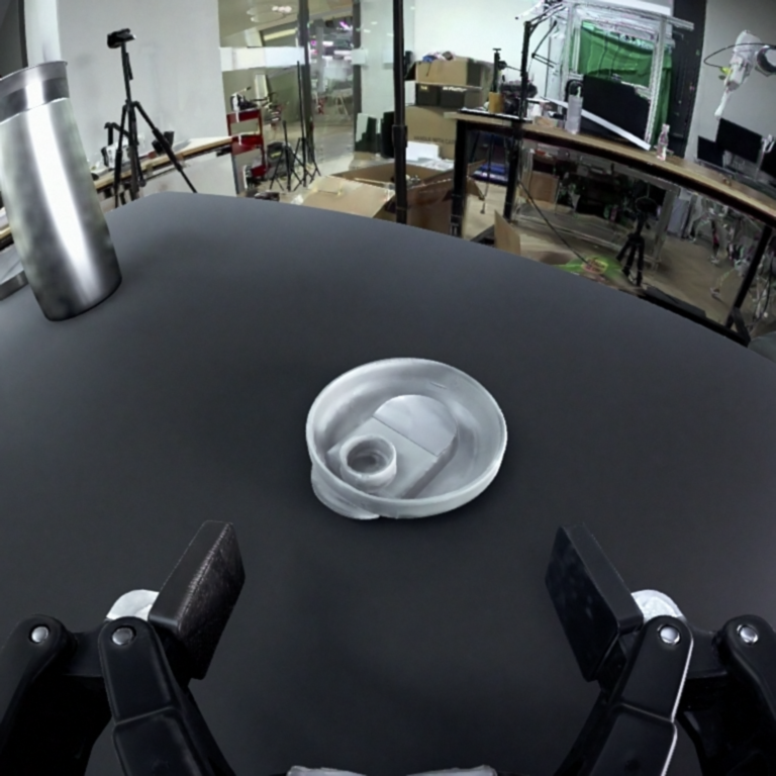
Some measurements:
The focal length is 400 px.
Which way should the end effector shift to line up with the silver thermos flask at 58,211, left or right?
left
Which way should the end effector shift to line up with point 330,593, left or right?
left
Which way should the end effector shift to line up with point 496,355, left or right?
right
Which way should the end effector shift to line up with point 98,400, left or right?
left
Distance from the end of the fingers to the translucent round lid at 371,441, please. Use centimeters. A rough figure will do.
6
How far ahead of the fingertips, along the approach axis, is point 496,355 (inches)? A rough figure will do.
6
